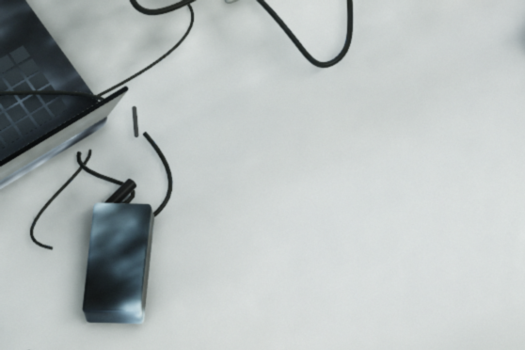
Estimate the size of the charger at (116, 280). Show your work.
Actual span ~ 12.6 cm
Opposite edges: (112, 323), (124, 203)
Span in the image = sqrt((124 - 112)**2 + (323 - 203)**2) = 121 px
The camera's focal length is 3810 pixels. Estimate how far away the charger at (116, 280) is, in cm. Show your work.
Depth = focal length * actual span / span in the image = 3810 * 12.6 / 121 = 396.7 cm
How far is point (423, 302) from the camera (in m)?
3.812
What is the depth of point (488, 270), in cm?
382.3
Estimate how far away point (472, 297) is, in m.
3.811
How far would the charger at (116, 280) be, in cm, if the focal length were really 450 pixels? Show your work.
Depth = focal length * actual span / span in the image = 450 * 12.6 / 121 = 46.9 cm
